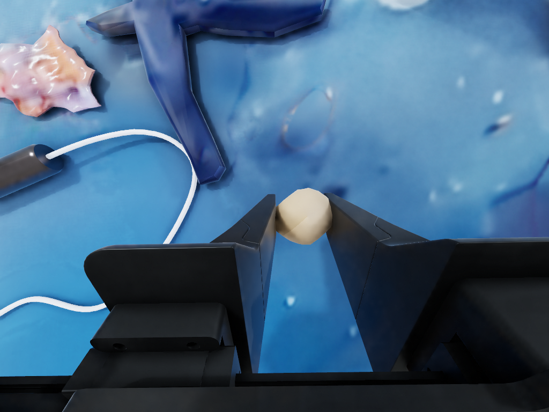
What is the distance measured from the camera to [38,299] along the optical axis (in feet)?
0.540

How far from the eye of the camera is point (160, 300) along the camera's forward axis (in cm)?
4.5

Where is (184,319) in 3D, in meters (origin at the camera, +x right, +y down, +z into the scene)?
(-0.018, 0.022, 0.042)

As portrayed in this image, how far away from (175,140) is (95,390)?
0.554 feet

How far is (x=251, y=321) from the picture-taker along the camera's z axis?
0.056m

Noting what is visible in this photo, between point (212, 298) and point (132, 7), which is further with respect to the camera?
point (132, 7)

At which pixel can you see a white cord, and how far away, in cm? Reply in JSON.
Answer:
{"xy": [156, 134], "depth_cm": 16.9}

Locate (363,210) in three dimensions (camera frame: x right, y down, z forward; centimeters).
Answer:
(3.5, 0.2, 8.5)

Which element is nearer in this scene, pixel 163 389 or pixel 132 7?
pixel 163 389

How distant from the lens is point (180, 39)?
171 millimetres

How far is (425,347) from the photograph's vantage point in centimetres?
5.2

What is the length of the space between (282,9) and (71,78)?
0.177 m

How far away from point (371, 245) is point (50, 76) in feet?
0.844

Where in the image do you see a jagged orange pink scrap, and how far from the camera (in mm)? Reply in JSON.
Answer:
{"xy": [60, 74], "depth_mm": 171}

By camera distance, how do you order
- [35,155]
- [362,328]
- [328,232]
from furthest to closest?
[35,155] → [328,232] → [362,328]

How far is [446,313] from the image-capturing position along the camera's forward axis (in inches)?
1.78

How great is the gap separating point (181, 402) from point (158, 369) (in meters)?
0.013

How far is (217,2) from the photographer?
0.568 ft

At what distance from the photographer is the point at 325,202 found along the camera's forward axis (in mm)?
95
